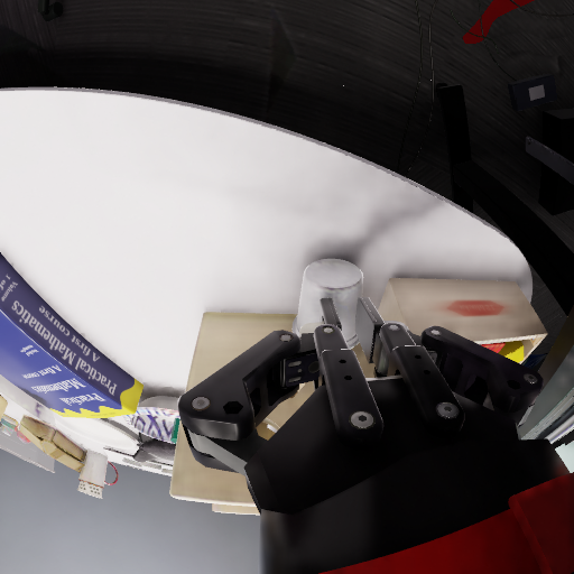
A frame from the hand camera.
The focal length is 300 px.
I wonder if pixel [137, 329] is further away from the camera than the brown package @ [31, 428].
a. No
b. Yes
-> a. No
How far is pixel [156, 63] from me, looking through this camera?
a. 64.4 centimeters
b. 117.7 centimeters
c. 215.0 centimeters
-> a. 64.4 centimeters
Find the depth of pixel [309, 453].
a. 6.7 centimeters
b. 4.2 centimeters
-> a. 6.7 centimeters
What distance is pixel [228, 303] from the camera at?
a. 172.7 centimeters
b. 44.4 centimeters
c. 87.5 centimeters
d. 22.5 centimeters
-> d. 22.5 centimeters
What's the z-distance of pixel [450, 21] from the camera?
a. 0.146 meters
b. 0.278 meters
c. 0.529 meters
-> c. 0.529 meters
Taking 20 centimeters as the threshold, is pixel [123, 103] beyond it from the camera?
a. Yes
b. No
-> b. No
